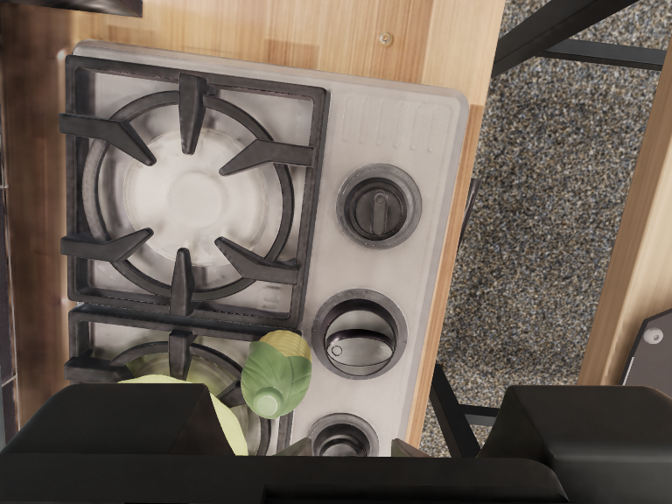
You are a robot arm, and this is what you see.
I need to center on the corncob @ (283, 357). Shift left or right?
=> Left
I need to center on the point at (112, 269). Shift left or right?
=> Left
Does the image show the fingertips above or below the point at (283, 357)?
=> Below
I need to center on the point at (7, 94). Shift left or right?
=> Left
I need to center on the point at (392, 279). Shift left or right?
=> Right
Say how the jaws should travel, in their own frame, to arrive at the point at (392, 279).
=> Right 2.5 cm; up 1.6 cm; forward 10.4 cm
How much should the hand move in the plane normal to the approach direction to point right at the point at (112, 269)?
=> Left 14.2 cm; up 2.0 cm
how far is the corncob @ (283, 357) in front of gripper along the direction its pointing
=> 5.4 cm
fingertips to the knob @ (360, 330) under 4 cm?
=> No
